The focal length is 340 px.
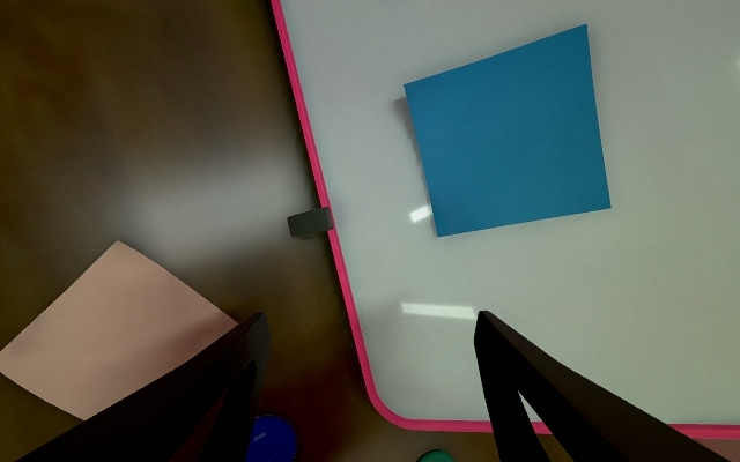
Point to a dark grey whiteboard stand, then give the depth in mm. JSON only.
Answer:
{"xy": [319, 223], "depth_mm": 176}

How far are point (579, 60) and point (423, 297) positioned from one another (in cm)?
12.7

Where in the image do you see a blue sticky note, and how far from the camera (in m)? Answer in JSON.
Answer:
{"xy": [496, 143], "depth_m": 0.156}

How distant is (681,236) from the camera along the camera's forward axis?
0.457 feet

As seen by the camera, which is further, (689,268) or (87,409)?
(87,409)

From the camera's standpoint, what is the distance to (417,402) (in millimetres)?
193

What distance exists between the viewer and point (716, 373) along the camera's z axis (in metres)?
0.14

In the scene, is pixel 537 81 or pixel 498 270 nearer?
pixel 537 81

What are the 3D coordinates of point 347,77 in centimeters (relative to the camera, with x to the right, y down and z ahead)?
(-1.2, -8.0, 17.6)

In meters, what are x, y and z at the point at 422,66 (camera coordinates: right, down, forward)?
(0.025, -0.079, 0.163)

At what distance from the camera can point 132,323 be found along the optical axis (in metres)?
0.17

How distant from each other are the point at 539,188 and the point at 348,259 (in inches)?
4.09

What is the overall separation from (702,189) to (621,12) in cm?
7.8

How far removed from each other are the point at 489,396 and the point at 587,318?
0.289 ft

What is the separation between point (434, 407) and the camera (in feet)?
0.62

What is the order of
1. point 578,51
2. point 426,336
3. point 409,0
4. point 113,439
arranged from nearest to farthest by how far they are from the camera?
point 113,439 < point 578,51 < point 409,0 < point 426,336

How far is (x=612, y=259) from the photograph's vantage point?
14.9 centimetres

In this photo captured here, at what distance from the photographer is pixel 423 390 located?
19.0 cm

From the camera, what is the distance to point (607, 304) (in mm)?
152
